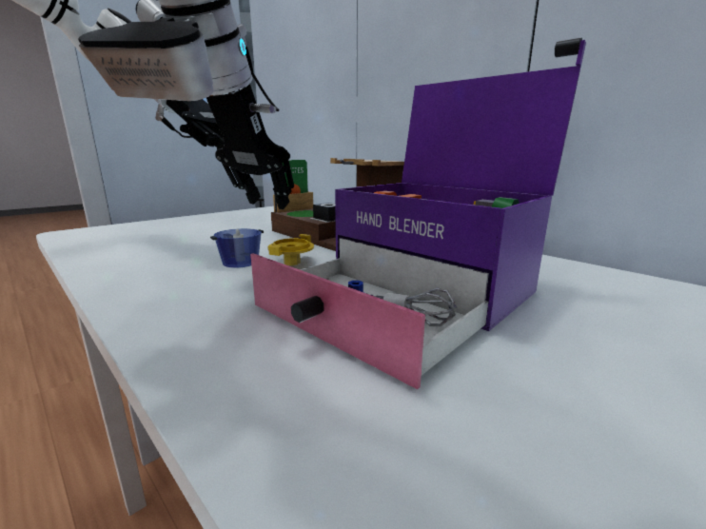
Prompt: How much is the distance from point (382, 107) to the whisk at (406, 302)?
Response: 0.580 m.

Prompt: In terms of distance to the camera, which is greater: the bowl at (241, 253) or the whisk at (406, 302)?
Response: The bowl.

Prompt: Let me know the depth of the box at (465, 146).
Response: 0.471 m.

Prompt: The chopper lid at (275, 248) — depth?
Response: 0.504 m.

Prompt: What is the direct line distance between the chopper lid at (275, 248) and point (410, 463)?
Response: 0.359 m.

